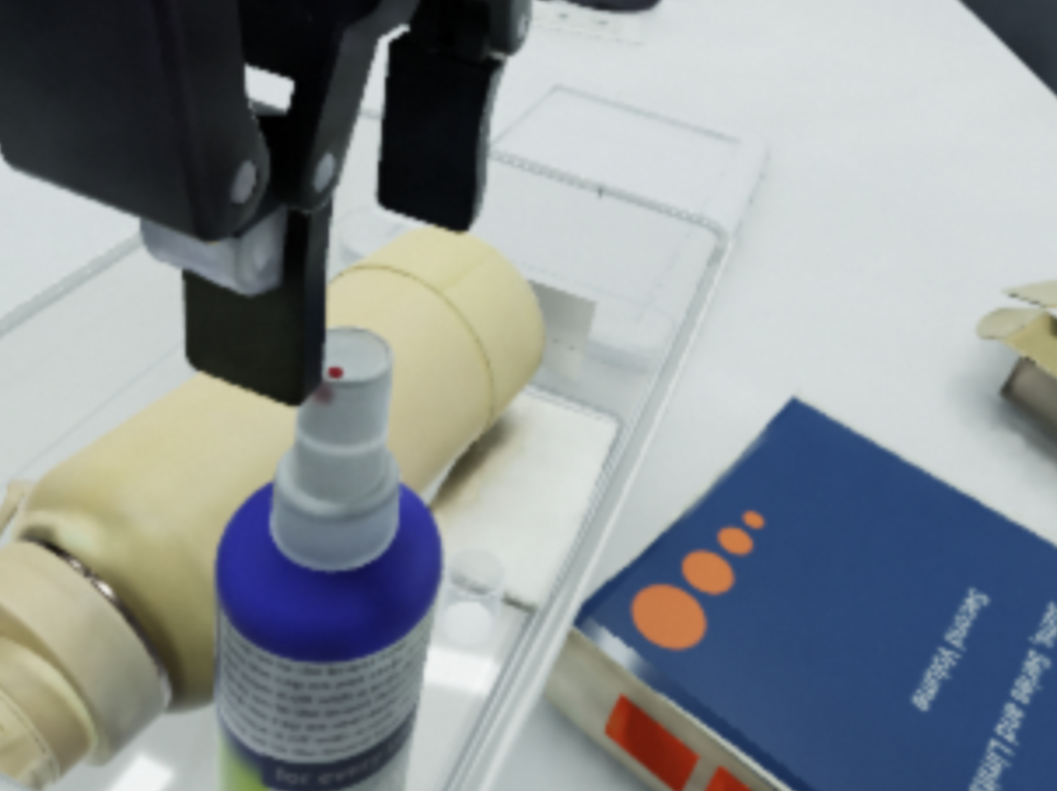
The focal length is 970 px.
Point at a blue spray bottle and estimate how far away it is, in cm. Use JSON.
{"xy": [288, 768], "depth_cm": 22.1}
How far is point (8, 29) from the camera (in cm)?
9.4
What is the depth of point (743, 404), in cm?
51.0
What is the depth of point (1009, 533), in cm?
39.7
